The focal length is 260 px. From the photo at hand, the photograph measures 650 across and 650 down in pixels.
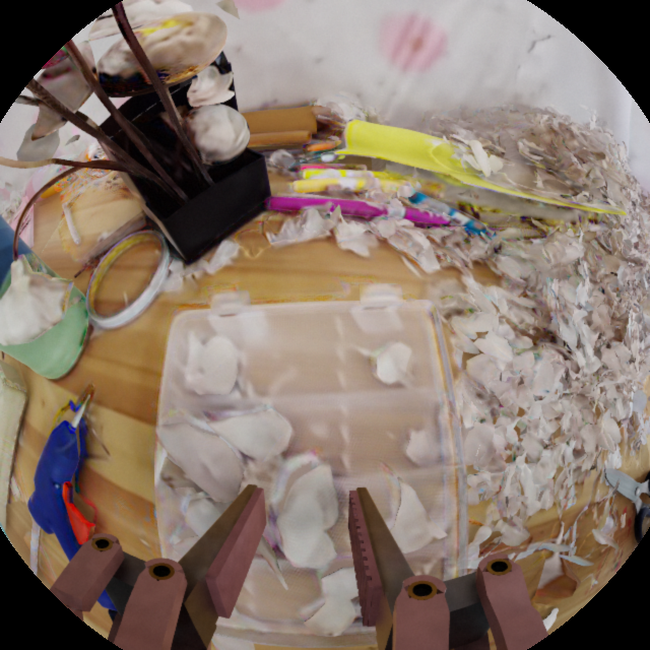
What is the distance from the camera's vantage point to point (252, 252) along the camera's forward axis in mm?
167

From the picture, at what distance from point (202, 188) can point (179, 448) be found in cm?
17.1

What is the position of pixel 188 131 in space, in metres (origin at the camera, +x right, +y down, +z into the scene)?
(-0.081, -0.115, 0.112)

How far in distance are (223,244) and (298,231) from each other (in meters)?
0.05

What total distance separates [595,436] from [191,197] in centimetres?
33.6

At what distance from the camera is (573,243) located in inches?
4.68

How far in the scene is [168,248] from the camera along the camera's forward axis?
0.560 ft

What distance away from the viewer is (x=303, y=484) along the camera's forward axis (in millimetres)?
99

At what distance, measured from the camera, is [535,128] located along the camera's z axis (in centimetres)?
14.1

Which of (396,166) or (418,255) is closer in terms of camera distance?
(418,255)

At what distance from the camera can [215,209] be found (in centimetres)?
15.7

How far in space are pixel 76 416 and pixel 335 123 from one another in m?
0.35

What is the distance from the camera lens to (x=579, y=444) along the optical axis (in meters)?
0.10

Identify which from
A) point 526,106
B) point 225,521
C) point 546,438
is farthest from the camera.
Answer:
point 526,106

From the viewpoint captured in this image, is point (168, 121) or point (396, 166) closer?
point (168, 121)

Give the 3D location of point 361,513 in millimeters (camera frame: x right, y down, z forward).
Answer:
(12, 64, 74)

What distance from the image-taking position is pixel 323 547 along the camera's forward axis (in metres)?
0.09
